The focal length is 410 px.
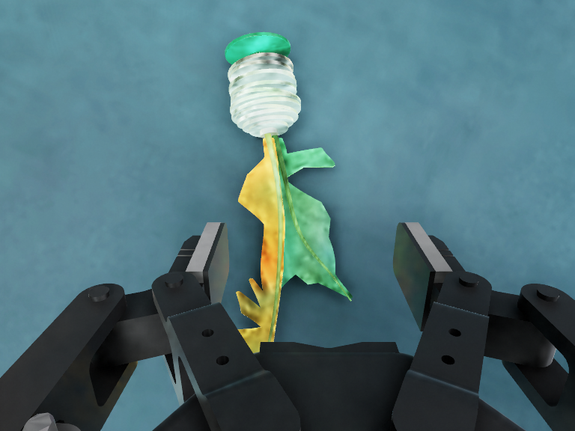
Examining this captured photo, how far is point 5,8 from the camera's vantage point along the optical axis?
246 mm

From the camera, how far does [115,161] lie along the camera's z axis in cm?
23.8

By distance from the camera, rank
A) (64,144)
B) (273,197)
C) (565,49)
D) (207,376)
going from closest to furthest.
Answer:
(207,376)
(273,197)
(64,144)
(565,49)

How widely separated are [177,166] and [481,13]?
214 millimetres

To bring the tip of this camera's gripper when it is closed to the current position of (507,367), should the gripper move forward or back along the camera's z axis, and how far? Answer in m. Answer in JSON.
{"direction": "back", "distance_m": 0.043}

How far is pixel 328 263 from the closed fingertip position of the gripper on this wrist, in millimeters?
74

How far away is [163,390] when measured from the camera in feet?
0.731

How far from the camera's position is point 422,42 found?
258mm

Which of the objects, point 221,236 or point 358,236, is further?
point 358,236

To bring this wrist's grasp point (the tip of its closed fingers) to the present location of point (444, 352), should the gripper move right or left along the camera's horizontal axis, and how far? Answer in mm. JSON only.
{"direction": "right", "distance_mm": 22}

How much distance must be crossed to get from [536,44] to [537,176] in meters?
0.086

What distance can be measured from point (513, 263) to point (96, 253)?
240 millimetres

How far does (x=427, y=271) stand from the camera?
0.123 metres

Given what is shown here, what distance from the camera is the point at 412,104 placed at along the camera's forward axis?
0.252m

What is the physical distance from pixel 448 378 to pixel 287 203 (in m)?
0.159

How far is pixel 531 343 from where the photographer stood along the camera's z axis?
10.8 centimetres

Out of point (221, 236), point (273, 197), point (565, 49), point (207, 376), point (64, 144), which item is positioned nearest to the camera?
point (207, 376)

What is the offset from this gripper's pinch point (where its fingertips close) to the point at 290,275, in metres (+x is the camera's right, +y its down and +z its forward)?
(-0.008, 0.022, 0.072)

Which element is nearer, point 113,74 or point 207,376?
point 207,376

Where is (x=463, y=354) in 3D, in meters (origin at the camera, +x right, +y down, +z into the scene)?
(0.035, 0.027, 0.081)

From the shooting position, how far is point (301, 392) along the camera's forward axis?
80mm

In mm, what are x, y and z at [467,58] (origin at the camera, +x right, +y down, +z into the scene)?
(113, -98, 258)

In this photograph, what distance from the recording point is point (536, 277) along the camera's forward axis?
242 millimetres

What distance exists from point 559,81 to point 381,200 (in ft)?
0.457

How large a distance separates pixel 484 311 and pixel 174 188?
0.182m

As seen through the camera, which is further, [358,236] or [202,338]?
[358,236]

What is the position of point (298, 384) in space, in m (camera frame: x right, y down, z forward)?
(0.002, 0.034, 0.082)
